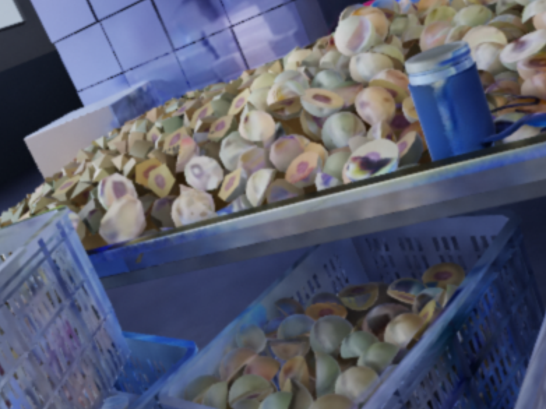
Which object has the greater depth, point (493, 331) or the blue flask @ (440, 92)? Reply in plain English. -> Point (493, 331) is further away.
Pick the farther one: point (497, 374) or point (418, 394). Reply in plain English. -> Farther: point (497, 374)
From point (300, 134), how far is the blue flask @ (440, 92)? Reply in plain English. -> Looks like 12.6in.
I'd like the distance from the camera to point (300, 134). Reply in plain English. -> 43.0in, roughly.
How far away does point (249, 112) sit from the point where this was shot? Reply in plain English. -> About 41.5in.
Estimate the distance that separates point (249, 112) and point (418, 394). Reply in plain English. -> Around 19.4in.
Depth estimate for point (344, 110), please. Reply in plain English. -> Its depth is about 42.1in.
